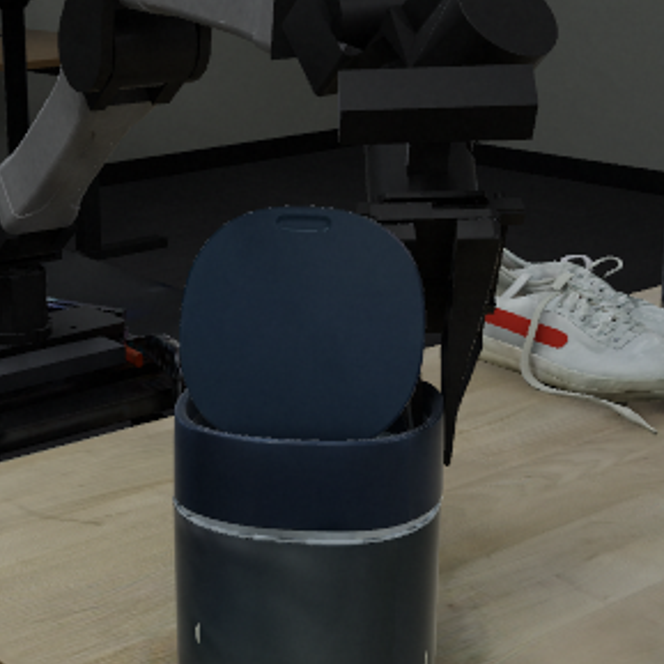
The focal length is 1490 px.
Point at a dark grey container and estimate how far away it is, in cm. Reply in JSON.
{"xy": [375, 619], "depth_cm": 69.8}
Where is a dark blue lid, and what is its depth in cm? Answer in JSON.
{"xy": [295, 382], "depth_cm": 69.1}
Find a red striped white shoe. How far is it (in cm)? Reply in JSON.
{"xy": [593, 364], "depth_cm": 115.5}
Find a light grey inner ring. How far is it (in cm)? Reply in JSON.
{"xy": [389, 531], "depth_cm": 69.1}
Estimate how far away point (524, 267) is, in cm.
134.3
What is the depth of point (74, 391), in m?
1.263
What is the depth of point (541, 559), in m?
0.883
